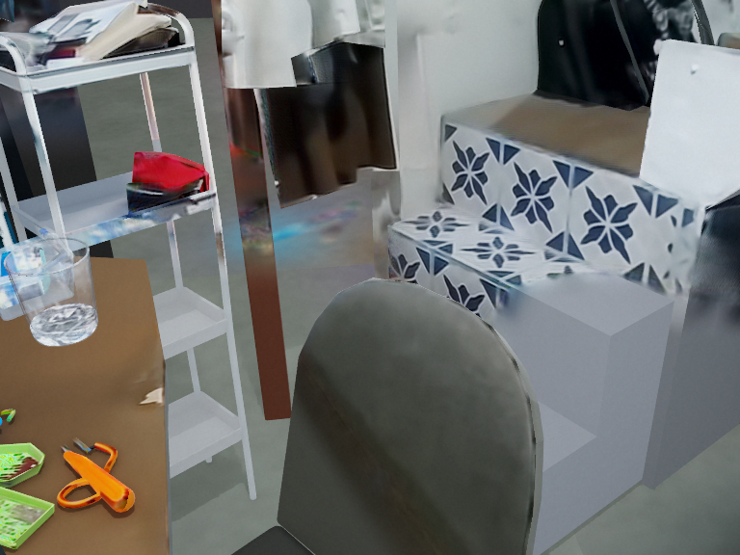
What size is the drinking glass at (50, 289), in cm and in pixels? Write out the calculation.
Actual size ≈ 12.4 cm
Edges: (44, 239), (58, 346)
Size in pixels = √((58 - 44)² + (346 - 239)²) = 108 px
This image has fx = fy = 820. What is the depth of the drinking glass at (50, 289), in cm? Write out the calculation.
Depth = focal length × actual size / size in pixels = 820 × 12.4 / 108 = 94.1 cm
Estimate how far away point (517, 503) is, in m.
0.900
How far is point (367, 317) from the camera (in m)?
1.055
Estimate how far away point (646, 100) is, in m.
1.878
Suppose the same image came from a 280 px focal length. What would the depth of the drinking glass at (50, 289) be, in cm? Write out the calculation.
Depth = focal length × actual size / size in pixels = 280 × 12.4 / 108 = 32.1 cm
